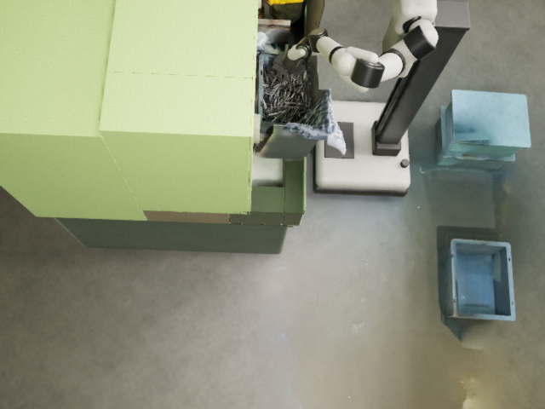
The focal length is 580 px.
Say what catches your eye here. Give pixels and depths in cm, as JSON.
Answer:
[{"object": "blue checked cloth", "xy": [335, 137], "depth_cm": 190.8}, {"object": "blue-grey crate", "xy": [469, 286], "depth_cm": 289.2}, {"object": "light blue crate", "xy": [492, 112], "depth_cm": 283.3}]

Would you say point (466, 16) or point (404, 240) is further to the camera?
point (404, 240)

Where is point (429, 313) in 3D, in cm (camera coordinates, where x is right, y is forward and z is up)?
(77.5, 284.2, -54.0)

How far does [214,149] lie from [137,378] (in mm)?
1533

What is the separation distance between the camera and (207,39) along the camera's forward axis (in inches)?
62.60

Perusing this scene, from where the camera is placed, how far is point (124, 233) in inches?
101.51

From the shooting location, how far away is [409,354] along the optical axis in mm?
2775

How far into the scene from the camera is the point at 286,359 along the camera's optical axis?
274.2cm

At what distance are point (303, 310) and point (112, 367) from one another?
93.9cm

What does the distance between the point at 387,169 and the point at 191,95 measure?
1554 millimetres

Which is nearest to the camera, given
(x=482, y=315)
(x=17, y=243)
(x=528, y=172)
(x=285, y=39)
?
(x=285, y=39)

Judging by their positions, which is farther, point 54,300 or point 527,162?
point 527,162

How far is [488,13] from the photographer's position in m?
3.433

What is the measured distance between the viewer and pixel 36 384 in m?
2.653

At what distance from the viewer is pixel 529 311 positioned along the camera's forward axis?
2.870 metres

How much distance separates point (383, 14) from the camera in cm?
339.6

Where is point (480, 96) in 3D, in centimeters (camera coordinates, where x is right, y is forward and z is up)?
(103.3, 285.9, 53.5)

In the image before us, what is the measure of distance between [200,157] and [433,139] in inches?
73.83
